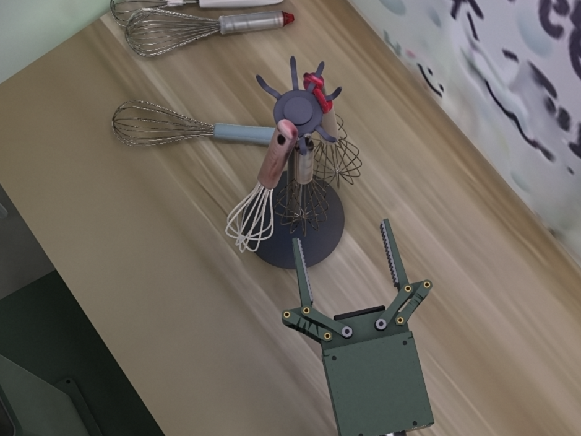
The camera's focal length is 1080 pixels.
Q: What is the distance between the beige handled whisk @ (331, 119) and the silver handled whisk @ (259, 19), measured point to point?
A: 1.5 ft
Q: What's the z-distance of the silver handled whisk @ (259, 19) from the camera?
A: 5.1 ft
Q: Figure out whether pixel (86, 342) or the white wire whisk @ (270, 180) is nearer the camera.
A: The white wire whisk @ (270, 180)
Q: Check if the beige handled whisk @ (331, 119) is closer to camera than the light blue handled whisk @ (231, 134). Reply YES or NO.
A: YES
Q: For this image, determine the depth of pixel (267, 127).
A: 4.9 ft
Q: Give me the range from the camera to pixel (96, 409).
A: 6.0 ft
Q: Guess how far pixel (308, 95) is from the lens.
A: 3.6 ft
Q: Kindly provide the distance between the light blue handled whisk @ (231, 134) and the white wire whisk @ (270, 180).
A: 1.2 ft
